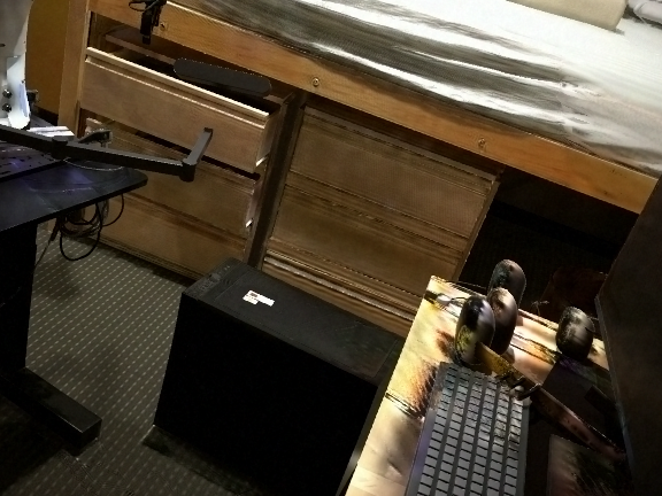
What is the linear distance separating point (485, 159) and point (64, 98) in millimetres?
1392

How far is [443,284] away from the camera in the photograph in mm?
1550

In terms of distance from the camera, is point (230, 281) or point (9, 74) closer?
point (9, 74)

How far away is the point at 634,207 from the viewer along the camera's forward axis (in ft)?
6.715

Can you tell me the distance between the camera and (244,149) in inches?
90.07

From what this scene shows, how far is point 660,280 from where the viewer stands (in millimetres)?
1111

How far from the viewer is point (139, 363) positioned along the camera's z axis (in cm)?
223.9

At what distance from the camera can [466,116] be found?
6.845ft

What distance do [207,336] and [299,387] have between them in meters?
0.264

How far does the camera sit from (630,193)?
6.678 feet

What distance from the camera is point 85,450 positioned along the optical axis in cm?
190.7

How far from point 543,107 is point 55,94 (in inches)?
87.49

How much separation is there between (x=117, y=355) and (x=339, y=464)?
2.661 feet

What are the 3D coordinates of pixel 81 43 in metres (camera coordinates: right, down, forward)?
(-0.796, -0.653, 2.359)

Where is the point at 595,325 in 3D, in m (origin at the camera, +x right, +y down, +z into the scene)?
(0.914, 0.268, 2.561)

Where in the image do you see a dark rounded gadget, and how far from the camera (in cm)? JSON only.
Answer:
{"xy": [491, 325], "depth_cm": 128.7}

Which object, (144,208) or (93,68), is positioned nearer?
(93,68)

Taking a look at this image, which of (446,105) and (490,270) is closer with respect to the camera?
(446,105)
